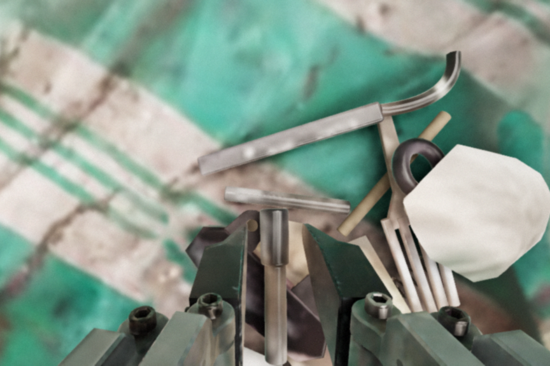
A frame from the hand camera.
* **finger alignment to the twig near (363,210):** 4 centimeters to the right, then 0 centimeters up
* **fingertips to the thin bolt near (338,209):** 3 centimeters to the right, then 0 centimeters up, then 2 centimeters forward
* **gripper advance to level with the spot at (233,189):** 2 centimeters
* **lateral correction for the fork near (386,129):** Right
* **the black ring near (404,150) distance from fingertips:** 6 centimeters
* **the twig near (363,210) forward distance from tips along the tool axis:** 2 centimeters
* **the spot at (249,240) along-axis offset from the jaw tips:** 1 centimeter
